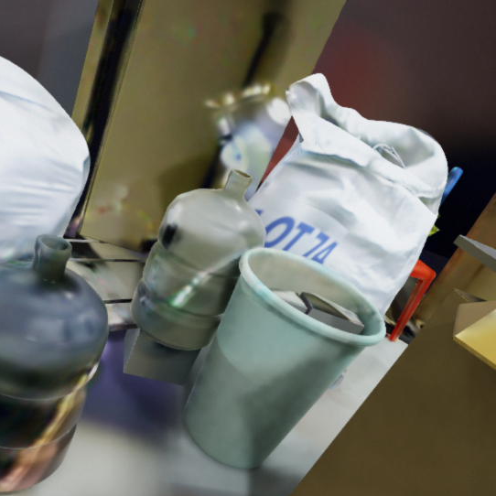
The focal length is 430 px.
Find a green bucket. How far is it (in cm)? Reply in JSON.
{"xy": [276, 344], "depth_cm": 89.7}
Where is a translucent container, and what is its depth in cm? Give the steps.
Position in the image: (195, 297)
Edges: (154, 340), (245, 173)
Size in pixels = sqrt((245 - 154)^2 + (340 - 173)^2) = 190 px
Real size: about 48.9 cm
Distance from the camera = focal length * real size / size in pixels = 430 * 48.9 / 190 = 110.7 cm
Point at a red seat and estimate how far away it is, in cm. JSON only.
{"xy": [425, 276], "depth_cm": 208.0}
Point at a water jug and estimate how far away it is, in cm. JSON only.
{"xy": [48, 347], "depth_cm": 66.8}
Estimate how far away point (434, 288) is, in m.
2.150
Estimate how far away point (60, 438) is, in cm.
83.8
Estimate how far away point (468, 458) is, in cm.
50.1
